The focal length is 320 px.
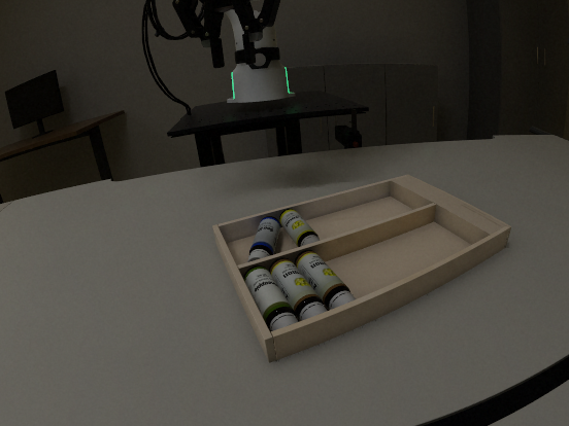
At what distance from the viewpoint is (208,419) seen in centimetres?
16.8

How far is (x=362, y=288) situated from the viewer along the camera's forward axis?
26.5cm

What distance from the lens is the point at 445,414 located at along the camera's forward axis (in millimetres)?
152

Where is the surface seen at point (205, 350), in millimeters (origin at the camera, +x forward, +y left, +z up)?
(222, 60, -106)

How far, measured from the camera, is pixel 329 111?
712mm

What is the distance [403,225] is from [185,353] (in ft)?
0.83

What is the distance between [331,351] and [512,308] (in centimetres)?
16.5

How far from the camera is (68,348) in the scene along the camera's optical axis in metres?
0.22

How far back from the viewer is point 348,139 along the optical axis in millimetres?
708

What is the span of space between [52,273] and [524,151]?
3.024 ft

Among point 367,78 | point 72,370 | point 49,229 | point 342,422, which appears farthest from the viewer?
point 367,78

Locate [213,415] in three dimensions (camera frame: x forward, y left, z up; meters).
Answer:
(0.171, 0.044, -0.130)

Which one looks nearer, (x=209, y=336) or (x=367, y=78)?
(x=209, y=336)

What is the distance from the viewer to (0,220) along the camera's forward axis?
516mm

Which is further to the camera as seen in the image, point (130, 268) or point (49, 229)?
point (49, 229)

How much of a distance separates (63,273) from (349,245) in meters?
0.34

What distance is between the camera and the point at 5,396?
0.524ft
